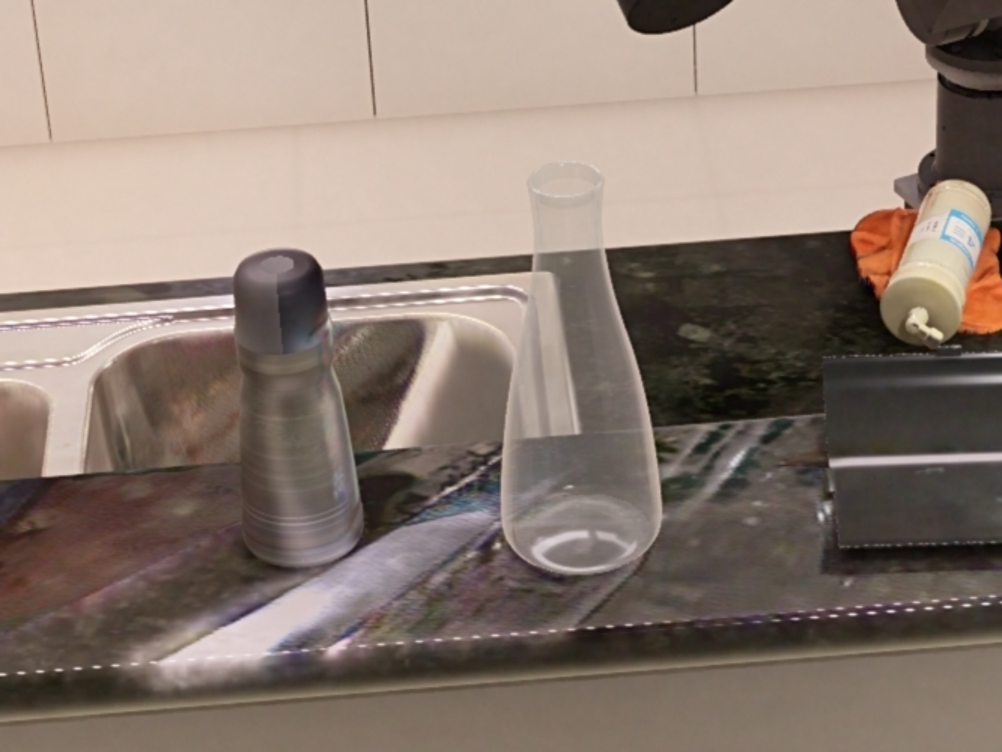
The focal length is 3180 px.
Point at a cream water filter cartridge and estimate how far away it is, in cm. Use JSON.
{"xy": [944, 253], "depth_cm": 249.5}
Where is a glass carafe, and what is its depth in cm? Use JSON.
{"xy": [584, 388], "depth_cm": 186.0}
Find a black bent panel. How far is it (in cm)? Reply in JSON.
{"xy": [980, 435], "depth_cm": 201.8}
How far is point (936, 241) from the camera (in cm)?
250.9
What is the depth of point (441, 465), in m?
2.025
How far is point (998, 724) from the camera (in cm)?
195.6
